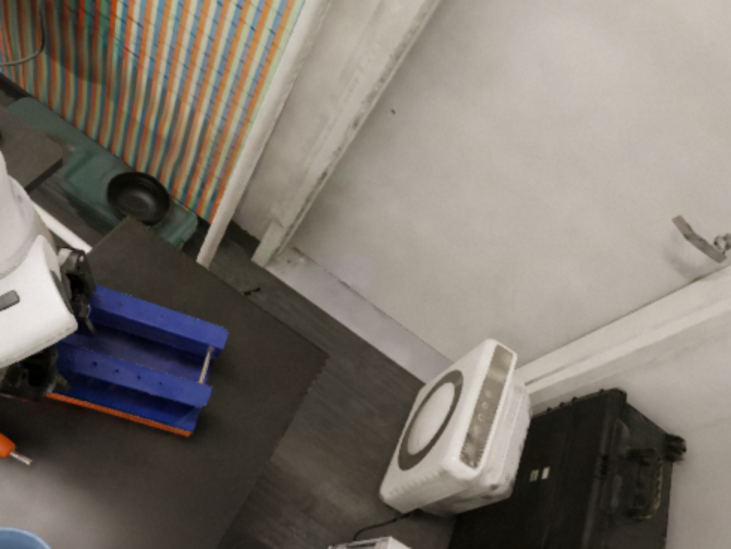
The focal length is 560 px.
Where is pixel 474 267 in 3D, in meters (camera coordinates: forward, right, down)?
(1.655, 0.322, -0.021)

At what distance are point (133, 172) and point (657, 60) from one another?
4.333 ft

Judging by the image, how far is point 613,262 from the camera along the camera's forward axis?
1432mm

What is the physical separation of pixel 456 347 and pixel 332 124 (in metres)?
0.96

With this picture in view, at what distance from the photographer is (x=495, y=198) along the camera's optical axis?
145.4cm

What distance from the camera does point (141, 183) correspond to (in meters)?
1.59

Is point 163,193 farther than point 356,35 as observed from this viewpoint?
Yes

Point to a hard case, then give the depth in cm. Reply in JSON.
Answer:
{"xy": [576, 537], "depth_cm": 129.1}

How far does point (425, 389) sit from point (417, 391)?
3.74 inches

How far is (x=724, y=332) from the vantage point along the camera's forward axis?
4.186 ft

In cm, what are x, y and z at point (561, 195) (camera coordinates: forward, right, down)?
(136.4, 47.5, -19.1)

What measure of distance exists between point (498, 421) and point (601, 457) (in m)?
0.26

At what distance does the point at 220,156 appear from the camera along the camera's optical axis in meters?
1.47

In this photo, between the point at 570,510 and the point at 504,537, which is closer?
the point at 570,510

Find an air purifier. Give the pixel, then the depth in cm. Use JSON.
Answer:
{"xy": [443, 465], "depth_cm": 134.2}

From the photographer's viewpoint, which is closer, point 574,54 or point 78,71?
point 574,54

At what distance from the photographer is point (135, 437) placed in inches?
23.58

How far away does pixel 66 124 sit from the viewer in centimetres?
163.4

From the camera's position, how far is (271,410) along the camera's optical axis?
67.8 centimetres
